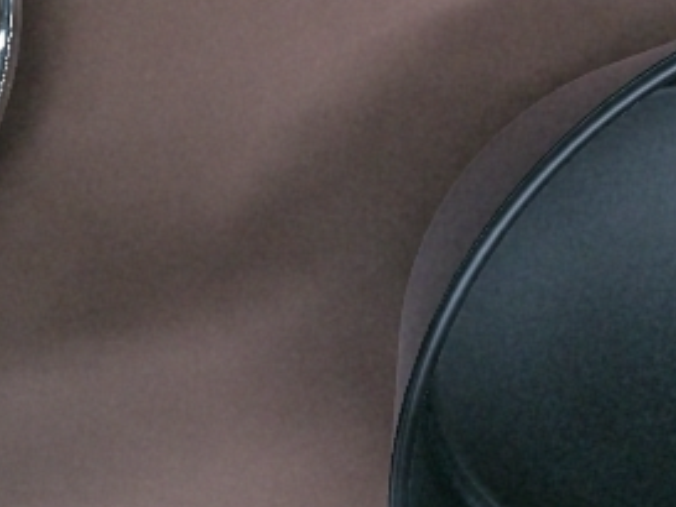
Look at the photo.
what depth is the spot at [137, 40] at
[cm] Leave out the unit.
18.7
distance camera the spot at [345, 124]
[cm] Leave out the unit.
18.8
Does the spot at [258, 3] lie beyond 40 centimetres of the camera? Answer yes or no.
No.
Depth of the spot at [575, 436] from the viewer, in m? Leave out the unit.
0.199
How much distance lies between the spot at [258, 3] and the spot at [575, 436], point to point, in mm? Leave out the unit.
148
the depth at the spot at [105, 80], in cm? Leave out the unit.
19.0
